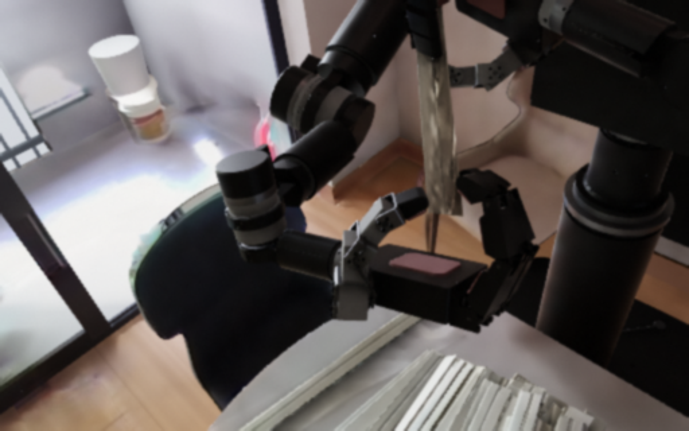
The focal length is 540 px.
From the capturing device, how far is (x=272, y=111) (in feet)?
3.010

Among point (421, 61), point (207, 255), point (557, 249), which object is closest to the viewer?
point (421, 61)

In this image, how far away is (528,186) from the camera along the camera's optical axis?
1806 millimetres

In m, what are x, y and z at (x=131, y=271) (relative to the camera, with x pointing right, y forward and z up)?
(-0.484, 1.229, -0.127)

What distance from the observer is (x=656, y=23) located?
1.511 feet

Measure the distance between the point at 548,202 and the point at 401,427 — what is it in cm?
108.1

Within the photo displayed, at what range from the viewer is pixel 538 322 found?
3.981 ft

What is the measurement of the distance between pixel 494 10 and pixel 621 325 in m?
0.781

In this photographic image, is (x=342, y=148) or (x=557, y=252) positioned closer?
(x=342, y=148)

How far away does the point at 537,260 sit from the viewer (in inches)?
64.43

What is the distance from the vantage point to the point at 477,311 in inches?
20.11

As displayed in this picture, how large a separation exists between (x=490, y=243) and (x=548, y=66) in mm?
443

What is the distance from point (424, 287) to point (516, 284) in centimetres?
10.0

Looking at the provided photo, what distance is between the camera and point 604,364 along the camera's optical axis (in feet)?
3.902

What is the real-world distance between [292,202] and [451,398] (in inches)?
16.87

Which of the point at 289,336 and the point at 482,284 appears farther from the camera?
the point at 289,336

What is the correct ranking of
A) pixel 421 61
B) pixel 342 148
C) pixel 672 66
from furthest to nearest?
1. pixel 342 148
2. pixel 421 61
3. pixel 672 66

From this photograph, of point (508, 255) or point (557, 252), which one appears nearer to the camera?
point (508, 255)

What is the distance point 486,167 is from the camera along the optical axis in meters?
1.896

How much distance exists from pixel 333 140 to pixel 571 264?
528 millimetres

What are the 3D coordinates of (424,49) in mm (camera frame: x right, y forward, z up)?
(90, 610, 187)

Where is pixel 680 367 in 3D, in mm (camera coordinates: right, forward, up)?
(830, 1339, -374)

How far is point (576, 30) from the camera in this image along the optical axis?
505mm
